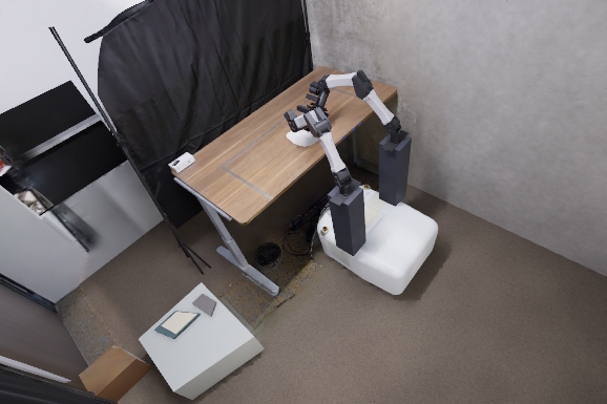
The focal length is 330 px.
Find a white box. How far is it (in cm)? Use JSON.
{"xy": [203, 360], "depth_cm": 191.7}
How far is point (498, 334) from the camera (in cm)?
204.2
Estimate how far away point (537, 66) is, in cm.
166.9
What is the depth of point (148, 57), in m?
1.752
